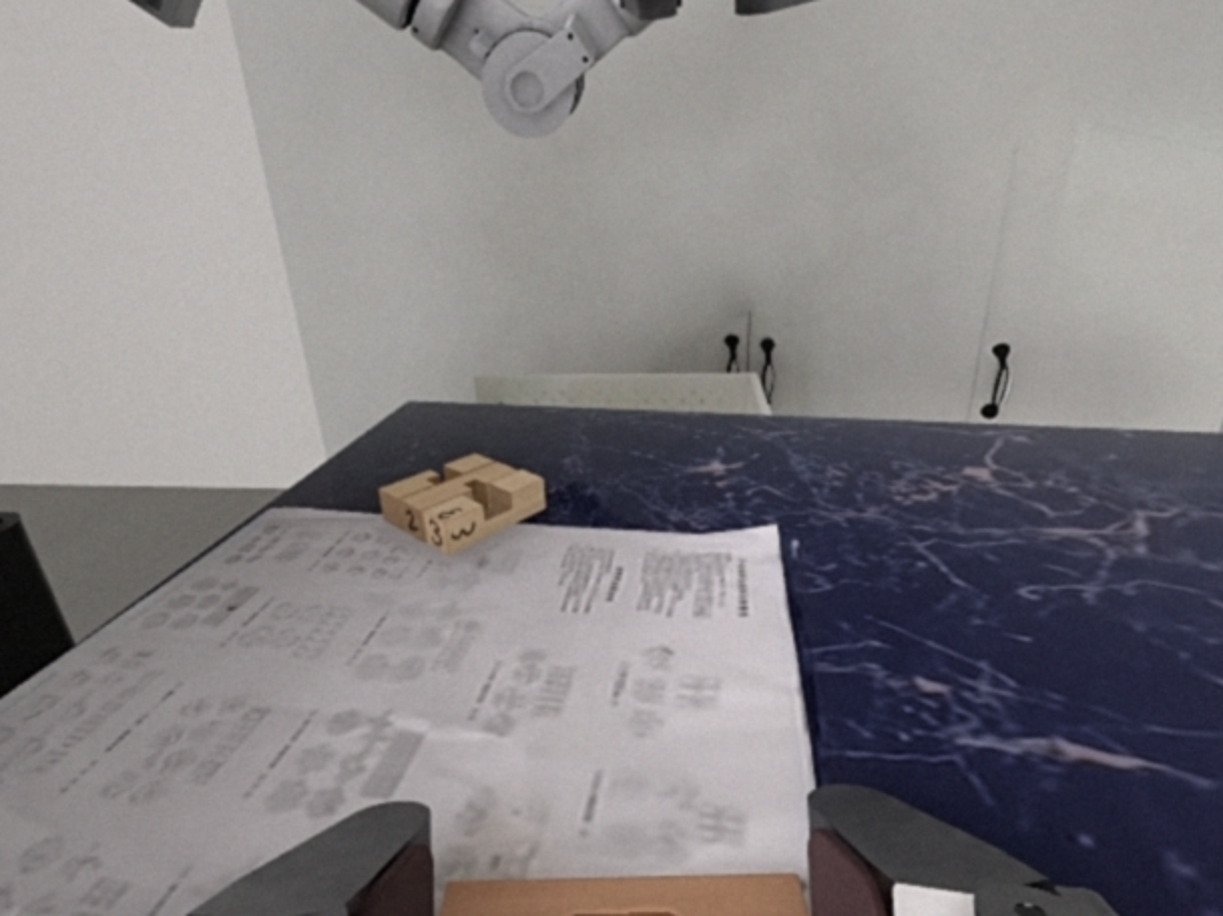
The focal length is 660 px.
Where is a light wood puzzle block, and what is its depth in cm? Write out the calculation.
Pixel: (517, 495)
Edge pixels: (428, 537), (544, 481)
Apparent span = sqrt((544 - 428)^2 + (537 - 481)^2) = 129 px
Real span ≈ 6.8 cm
Distance from the camera = focal length * real span / apparent span = 660 * 6.8 / 129 = 34.8 cm
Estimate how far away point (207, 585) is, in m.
0.31
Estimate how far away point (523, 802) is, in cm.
20.3
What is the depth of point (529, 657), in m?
0.26
